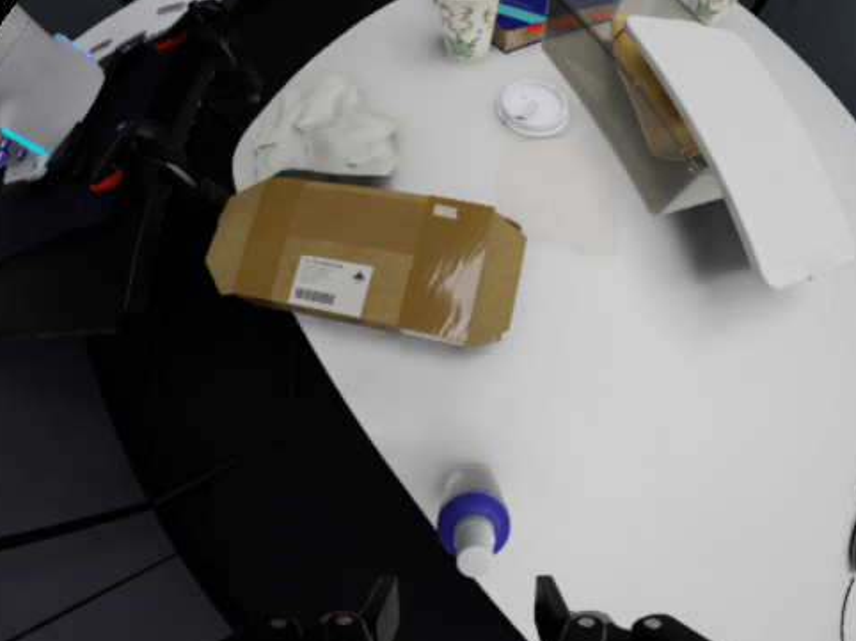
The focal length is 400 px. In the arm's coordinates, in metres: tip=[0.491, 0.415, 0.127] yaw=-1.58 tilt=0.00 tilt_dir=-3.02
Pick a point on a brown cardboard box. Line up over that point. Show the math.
Brown cardboard box: pixel (373, 277)
Going straight down, the gripper lands at: (467, 552)
Gap right in the picture ≈ -0.086 m
Gap up in the picture ≈ 0.186 m
Picture right, in the arm's axes = (cos(yaw), sin(yaw)) = (cos(-1.58), sin(-1.58)) = (-0.009, -1.000)
Picture up, in the arm's axes = (-sin(yaw), cos(yaw)) = (1.000, -0.009)
Move = gap right * picture right + gap up * picture up = -0.086 * (-0.009, -1.000) + 0.186 * (1.000, -0.009) = (0.187, 0.084) m
New position = tip + move = (0.491, 0.415) + (0.187, 0.084) = (0.678, 0.499) m
Length of the move = sqrt(0.187^2 + 0.084^2) = 0.205 m
Lined up before the move (within 0.02 m)? 0.205 >= 0.02, so no
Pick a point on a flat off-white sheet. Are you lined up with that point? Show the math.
Flat off-white sheet: pixel (574, 212)
Going straight down, the gripper lands at: (467, 552)
Gap right in the picture ≈ 0.114 m
Gap up in the picture ≈ 0.282 m
Picture right, in the arm's axes = (cos(yaw), sin(yaw)) = (cos(-1.58), sin(-1.58)) = (-0.009, -1.000)
Picture up, in the arm's axes = (-sin(yaw), cos(yaw)) = (1.000, -0.009)
Move = gap right * picture right + gap up * picture up = 0.114 * (-0.009, -1.000) + 0.282 * (1.000, -0.009) = (0.281, -0.117) m
New position = tip + move = (0.491, 0.415) + (0.281, -0.117) = (0.772, 0.298) m
Length of the move = sqrt(0.281^2 + (-0.117)^2) = 0.304 m
Lined up (within 0.02 m)? 0.304 >= 0.02, so no
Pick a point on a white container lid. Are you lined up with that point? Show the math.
White container lid: pixel (808, 217)
Going straight down, the gripper lands at: (467, 552)
Gap right in the picture ≈ 0.348 m
Gap up in the picture ≈ 0.252 m
Picture right, in the arm's axes = (cos(yaw), sin(yaw)) = (cos(-1.58), sin(-1.58)) = (-0.009, -1.000)
Picture up, in the arm's axes = (-sin(yaw), cos(yaw)) = (1.000, -0.009)
Move = gap right * picture right + gap up * picture up = 0.348 * (-0.009, -1.000) + 0.252 * (1.000, -0.009) = (0.249, -0.350) m
New position = tip + move = (0.491, 0.415) + (0.249, -0.350) = (0.740, 0.065) m
Length of the move = sqrt(0.249^2 + (-0.350)^2) = 0.430 m
Lined up (within 0.02 m)? 0.430 >= 0.02, so no
